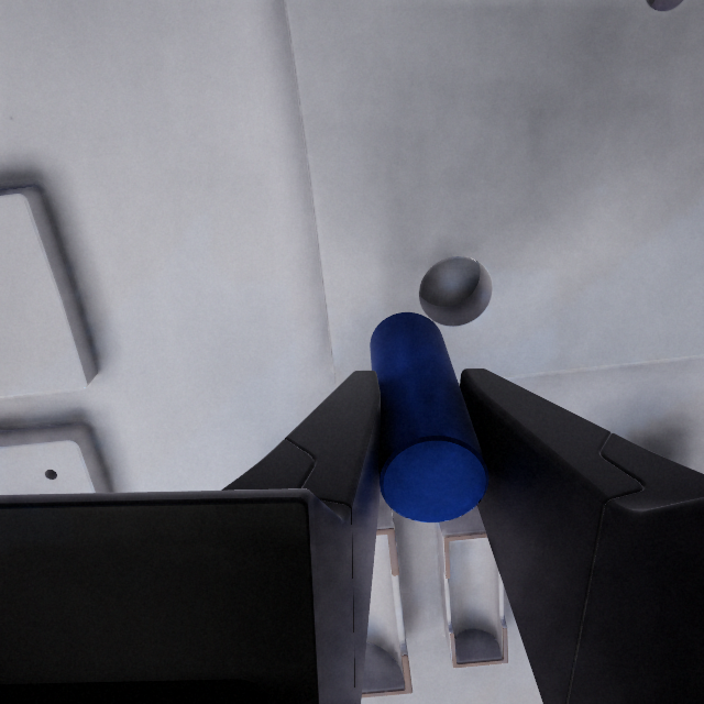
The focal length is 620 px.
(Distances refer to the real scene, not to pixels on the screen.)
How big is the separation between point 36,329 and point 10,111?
0.051 m

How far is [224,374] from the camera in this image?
0.554ft

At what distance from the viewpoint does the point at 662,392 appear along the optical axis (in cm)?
17.4

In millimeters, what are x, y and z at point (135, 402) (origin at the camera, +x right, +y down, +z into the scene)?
(-60, 14, 172)

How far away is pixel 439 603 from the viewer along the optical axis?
0.672 ft

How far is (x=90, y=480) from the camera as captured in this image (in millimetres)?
172

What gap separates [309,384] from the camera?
0.171m

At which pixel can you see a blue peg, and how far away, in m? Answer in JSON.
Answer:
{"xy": [433, 407], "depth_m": 0.094}

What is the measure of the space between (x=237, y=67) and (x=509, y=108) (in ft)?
0.199

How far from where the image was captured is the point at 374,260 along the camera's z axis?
0.467ft

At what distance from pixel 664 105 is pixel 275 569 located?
0.133 m

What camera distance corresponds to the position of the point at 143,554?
3.8 cm

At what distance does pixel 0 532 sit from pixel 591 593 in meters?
0.055

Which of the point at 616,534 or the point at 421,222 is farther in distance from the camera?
the point at 421,222

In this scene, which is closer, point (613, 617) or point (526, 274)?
point (613, 617)

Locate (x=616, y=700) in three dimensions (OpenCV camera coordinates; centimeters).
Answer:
(2.6, 3.4, 6.1)

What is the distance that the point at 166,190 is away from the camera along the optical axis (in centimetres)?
14.9

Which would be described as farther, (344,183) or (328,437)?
(344,183)
